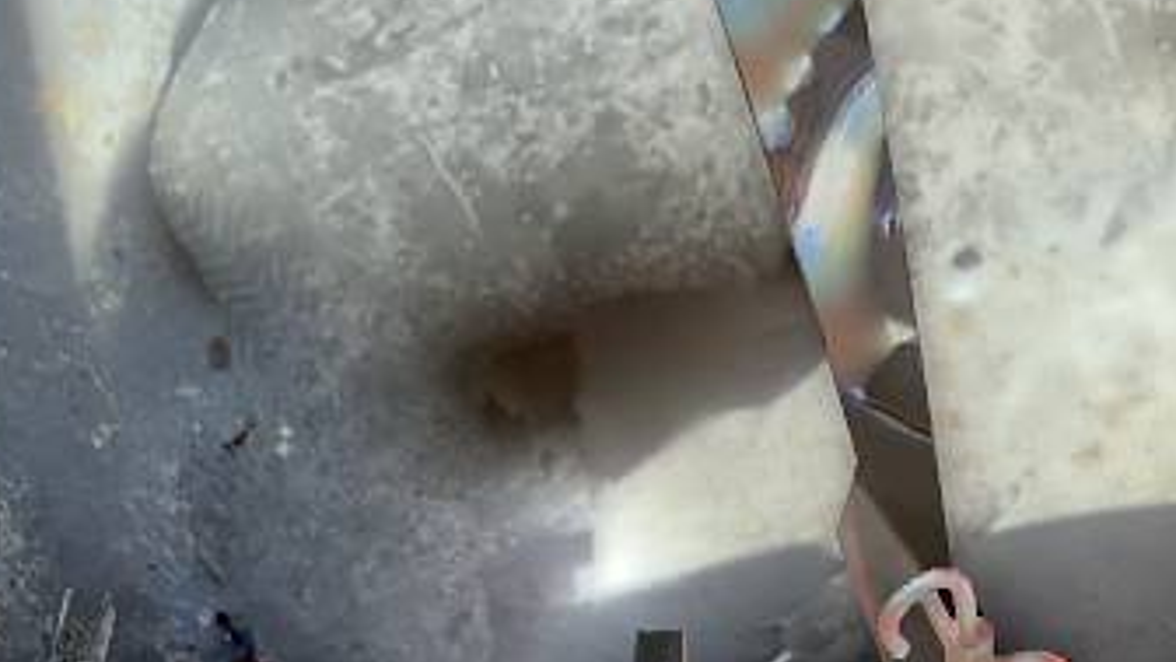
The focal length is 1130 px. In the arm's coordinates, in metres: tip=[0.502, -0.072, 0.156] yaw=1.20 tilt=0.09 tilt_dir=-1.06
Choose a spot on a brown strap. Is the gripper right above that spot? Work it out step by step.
Brown strap: pixel (803, 26)
Going straight down, the gripper lands at: (862, 348)
Error right in the picture ≈ -0.016 m
Error up in the picture ≈ 0.098 m
Picture right, in the arm's axes = (cos(yaw), sin(yaw)) = (cos(1.20), sin(1.20)) = (0.362, 0.932)
Picture up, in the arm's axes = (-sin(yaw), cos(yaw)) = (-0.932, 0.362)
Move = error right · picture right + error up · picture up = -0.016 · (0.362, 0.932) + 0.098 · (-0.932, 0.362) = (-0.097, 0.021) m
Target = tip + move = (0.502, -0.072) + (-0.097, 0.021) = (0.405, -0.051) m
Length of the move = √((-0.097)² + 0.021²) = 0.099 m
Lined up (within 0.02 m)? 0.099 ≥ 0.02, so no
